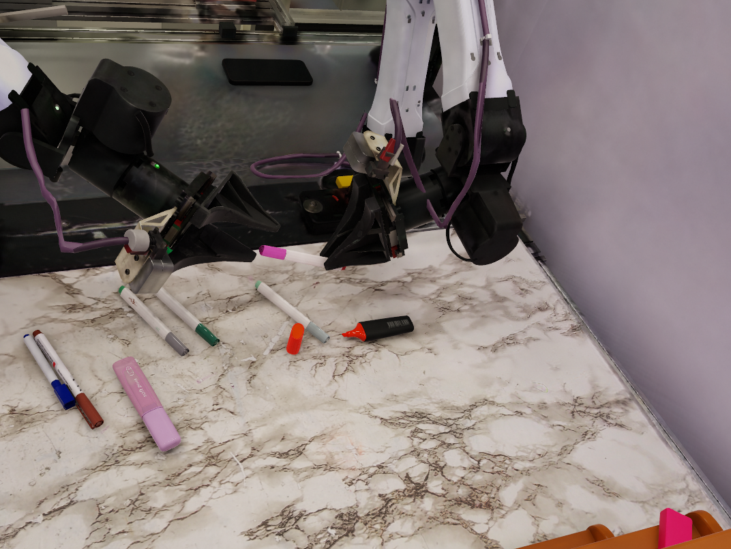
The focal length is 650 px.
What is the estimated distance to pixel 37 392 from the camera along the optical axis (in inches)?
26.58

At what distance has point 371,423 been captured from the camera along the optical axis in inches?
29.68

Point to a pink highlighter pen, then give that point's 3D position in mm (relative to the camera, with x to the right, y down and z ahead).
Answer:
(136, 388), at (-248, 123, 689)

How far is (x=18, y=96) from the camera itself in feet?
1.866

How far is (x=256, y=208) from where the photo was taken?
710 mm

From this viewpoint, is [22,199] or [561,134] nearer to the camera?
[22,199]

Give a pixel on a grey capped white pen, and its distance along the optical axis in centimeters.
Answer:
(292, 315), 82.4 centimeters

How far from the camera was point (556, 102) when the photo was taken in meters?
1.022

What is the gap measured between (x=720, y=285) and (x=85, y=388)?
762 mm

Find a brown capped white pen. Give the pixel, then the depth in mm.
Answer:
[50, 354], 698 mm

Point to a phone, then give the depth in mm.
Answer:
(278, 70), 1203 mm

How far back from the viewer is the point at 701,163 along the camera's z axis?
0.824 m

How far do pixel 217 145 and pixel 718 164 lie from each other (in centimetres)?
70.5

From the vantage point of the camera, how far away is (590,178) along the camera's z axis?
0.980 meters

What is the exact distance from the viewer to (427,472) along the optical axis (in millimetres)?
729

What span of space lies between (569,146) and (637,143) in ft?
0.403

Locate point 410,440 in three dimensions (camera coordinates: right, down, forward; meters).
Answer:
(0.052, 0.193, 0.751)

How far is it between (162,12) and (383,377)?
2.870ft

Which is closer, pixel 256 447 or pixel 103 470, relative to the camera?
pixel 103 470

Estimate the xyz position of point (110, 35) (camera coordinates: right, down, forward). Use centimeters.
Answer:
(-46.7, -43.6, 117.1)

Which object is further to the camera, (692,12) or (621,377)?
(621,377)
